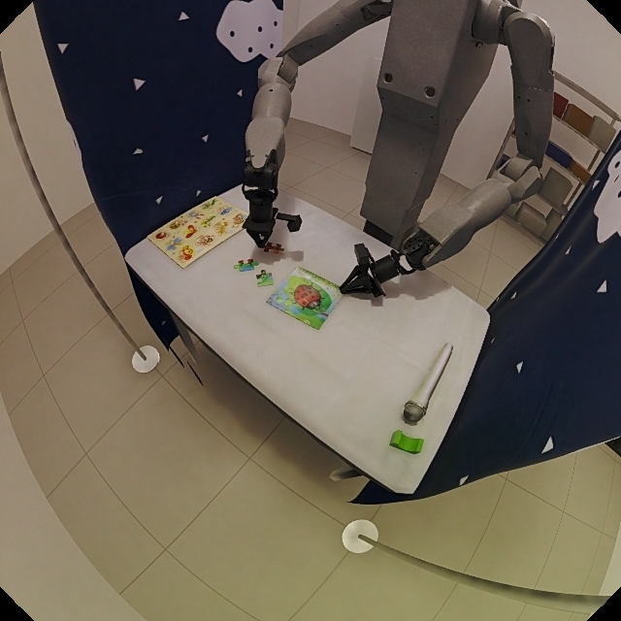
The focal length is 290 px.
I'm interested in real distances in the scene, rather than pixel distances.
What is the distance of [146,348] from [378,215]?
51.20 inches

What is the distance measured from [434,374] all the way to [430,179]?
1.918ft

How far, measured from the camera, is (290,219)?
26.50 inches

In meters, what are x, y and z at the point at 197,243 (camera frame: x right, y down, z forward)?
(-0.338, -0.202, 0.794)

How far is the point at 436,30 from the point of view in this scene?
37.2 cm

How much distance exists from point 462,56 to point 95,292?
134.6 centimetres

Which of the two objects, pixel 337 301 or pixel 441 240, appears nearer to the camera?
pixel 441 240

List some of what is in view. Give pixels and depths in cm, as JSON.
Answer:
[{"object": "ladybug puzzle board", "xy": [301, 308], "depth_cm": 69.8}, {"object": "silver microphone", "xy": [412, 411], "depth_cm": 52.4}, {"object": "wooden insect peg puzzle board", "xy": [236, 211], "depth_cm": 90.1}, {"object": "green arch building block", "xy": [408, 447], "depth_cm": 50.9}]

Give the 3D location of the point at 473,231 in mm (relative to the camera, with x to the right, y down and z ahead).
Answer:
(408, -199, 621)

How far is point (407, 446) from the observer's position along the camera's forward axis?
511 millimetres

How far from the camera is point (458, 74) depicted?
0.457m

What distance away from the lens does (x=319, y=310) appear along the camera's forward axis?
27.58 inches

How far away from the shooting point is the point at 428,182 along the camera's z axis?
2.548ft

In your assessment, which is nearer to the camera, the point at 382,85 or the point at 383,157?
the point at 382,85

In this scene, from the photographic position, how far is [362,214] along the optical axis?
3.155 ft

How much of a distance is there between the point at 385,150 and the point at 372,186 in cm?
14.0

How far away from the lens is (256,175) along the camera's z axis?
0.570 m

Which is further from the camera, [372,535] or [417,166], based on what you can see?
[372,535]
